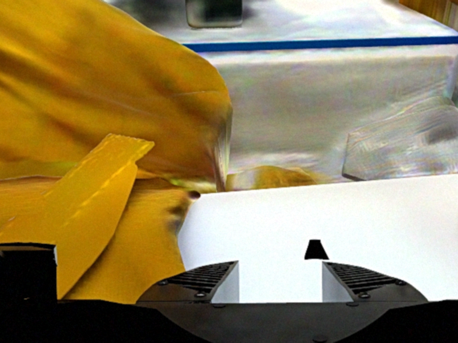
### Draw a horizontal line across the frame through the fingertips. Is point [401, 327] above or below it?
In the frame, point [401, 327] is below the fingertips.

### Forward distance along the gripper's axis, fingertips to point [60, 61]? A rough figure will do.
Something like 30 cm.

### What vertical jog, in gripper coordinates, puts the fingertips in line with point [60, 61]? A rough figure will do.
Go 18 cm up.

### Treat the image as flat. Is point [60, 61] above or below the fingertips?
Point [60, 61] appears above the fingertips in the image.

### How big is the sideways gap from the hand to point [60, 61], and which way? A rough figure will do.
About 24 cm to the left, I think.

